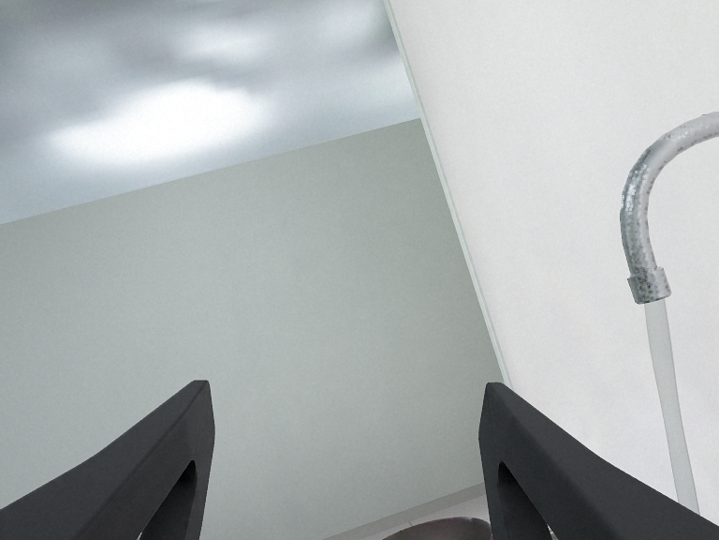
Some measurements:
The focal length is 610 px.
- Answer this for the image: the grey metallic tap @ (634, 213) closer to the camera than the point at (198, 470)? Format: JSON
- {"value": false}
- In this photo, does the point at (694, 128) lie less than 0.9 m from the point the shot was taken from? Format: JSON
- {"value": true}
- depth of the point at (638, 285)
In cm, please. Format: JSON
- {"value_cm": 39.3}
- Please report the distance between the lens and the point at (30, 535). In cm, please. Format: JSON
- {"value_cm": 6.1}
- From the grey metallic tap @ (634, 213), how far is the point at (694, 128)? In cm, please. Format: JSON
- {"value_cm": 7.0}
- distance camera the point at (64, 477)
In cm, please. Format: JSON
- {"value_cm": 7.3}
